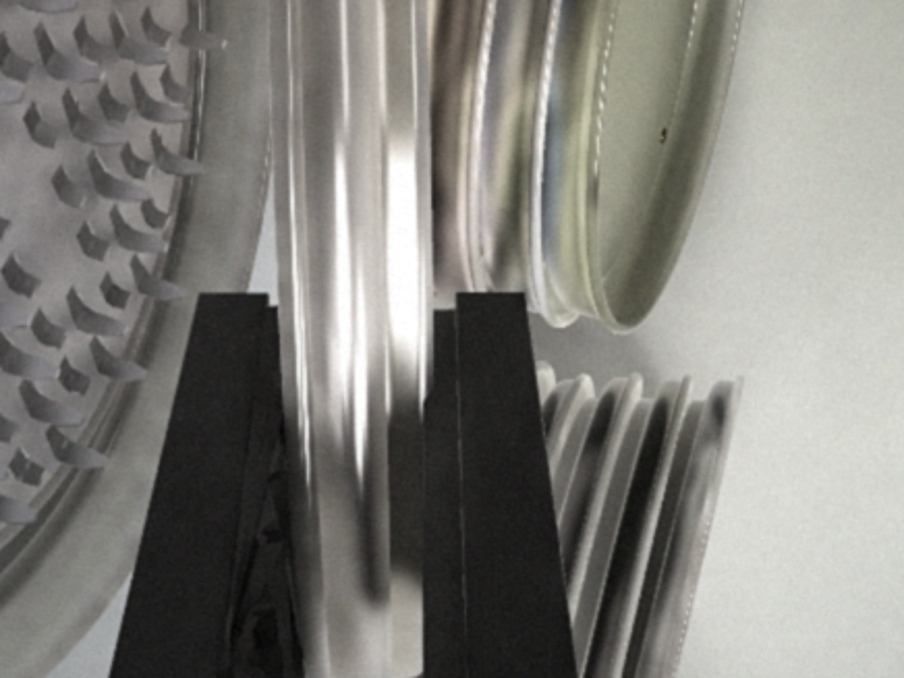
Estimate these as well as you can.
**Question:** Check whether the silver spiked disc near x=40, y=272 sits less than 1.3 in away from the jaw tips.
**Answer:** No

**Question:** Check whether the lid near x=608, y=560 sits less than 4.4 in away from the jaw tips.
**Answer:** No

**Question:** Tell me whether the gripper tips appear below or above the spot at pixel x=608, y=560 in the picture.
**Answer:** Above

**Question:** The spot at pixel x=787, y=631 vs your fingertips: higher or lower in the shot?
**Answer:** Lower

